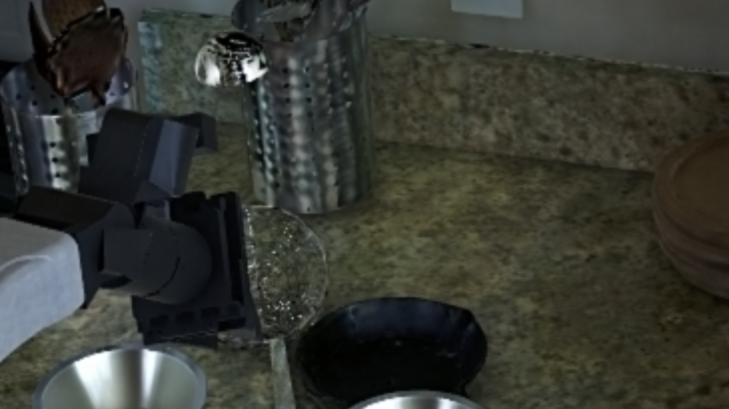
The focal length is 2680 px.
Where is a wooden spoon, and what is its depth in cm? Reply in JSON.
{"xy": [100, 50], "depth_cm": 225.7}
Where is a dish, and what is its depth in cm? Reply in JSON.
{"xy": [78, 400], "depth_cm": 218.2}
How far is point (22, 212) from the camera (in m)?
1.742
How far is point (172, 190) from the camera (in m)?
1.809
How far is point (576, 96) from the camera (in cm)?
242.1
